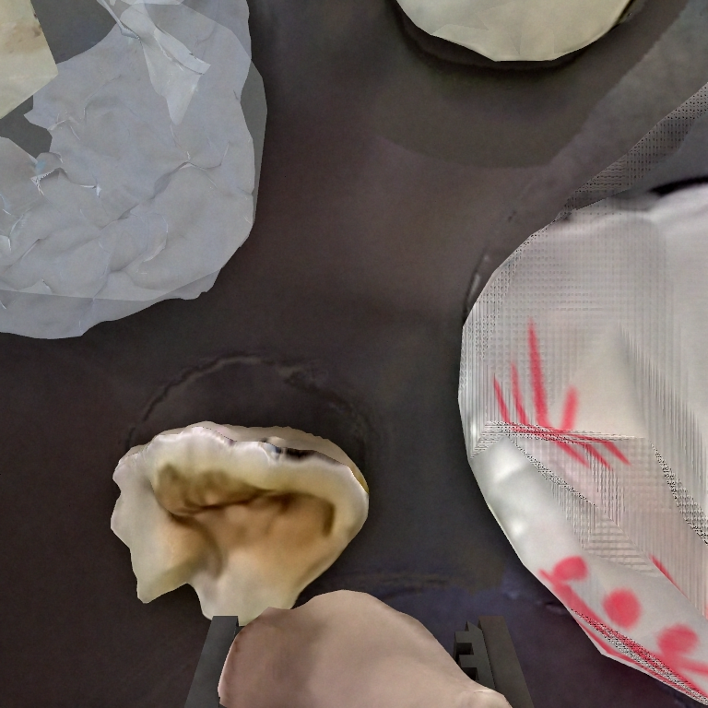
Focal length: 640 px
By my estimate, the point at (48, 402) is 0.20 meters from the camera.
The estimated distance from the point at (321, 182) to the point at (560, 661) is 0.16 meters.
Straight-line distance, the point at (465, 239) to the point at (180, 340): 0.09 meters.
The point at (180, 340) appears at a camera distance of 0.20 meters.
In the real scene, the point at (48, 402) and the point at (112, 357) are separated by 0.02 meters, point to point.
